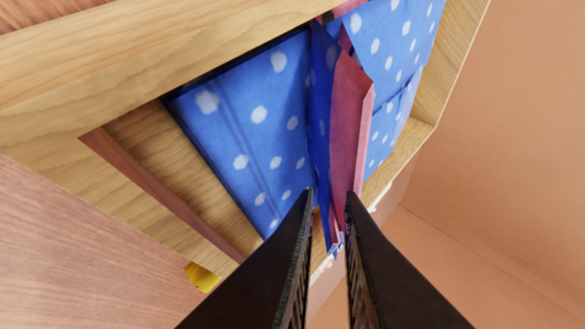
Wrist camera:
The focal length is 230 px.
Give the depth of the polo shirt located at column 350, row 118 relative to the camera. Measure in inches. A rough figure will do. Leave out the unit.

3

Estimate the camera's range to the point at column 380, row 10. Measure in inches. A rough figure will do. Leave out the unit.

5

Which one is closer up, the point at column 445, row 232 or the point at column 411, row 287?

point at column 411, row 287

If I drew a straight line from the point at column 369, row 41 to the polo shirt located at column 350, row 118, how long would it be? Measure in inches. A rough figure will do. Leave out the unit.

3

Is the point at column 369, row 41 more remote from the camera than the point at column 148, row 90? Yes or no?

Yes

